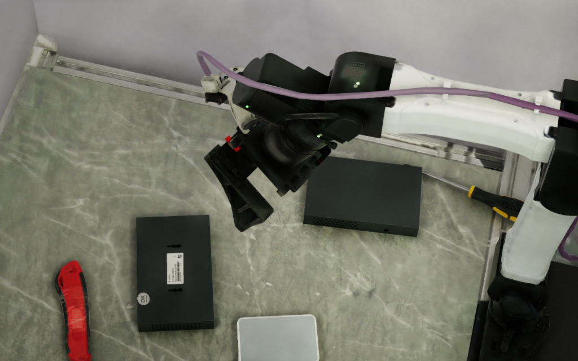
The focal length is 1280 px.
Operator: What distance is the plain black flat box seen at (337, 206) from the camera at? [m]
Robot: The plain black flat box seen at (337, 206) sits 1.77 m from the camera.
Operator: Looking at this photo, what's the depth of the red utility knife seen at (74, 317)? [m]
Robot: The camera sees the red utility knife seen at (74, 317) at a depth of 1.67 m.
Operator: How far away from the viewer does pixel (482, 210) sit? [m]
Robot: The range from the camera to pixel (482, 210) is 1.81 m.
Operator: Checking: how far is pixel (442, 61) from my camera right now? [m]
Robot: Seen from the camera, pixel (442, 61) lies at a depth of 1.77 m.
Operator: Checking: how far is pixel (88, 265) from my camera right now? [m]
Robot: In camera coordinates, pixel (88, 265) has a depth of 1.73 m.
Operator: How far from the camera would you say pixel (86, 205) is? [m]
Robot: In this image, the depth of pixel (86, 205) is roughly 1.78 m.
